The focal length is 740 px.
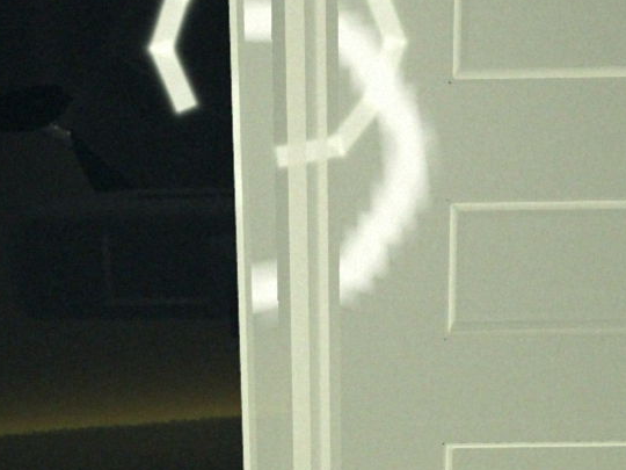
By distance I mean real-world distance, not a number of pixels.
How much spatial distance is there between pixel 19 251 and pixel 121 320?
22 millimetres

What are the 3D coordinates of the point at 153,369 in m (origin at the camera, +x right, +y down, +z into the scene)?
(-0.030, 0.025, 0.139)

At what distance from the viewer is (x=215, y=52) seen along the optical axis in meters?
0.129

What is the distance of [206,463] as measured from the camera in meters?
0.142

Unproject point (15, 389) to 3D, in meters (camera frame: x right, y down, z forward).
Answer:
(-0.056, 0.029, 0.139)

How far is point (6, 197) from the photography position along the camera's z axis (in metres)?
0.133

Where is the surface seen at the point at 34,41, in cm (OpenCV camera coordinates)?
(-4.8, -3.4, 12.8)

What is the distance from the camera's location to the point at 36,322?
13.7 cm

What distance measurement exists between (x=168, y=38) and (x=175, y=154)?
20 mm

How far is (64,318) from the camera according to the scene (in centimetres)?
13.7

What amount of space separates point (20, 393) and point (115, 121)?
0.055 meters

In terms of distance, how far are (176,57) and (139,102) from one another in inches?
0.40

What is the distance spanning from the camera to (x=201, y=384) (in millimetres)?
139

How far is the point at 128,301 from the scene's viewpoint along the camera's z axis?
136 millimetres

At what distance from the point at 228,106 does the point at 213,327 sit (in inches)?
1.60

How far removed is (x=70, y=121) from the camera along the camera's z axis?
131 millimetres

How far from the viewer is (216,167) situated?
132 mm

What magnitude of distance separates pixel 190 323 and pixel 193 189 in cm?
2.5
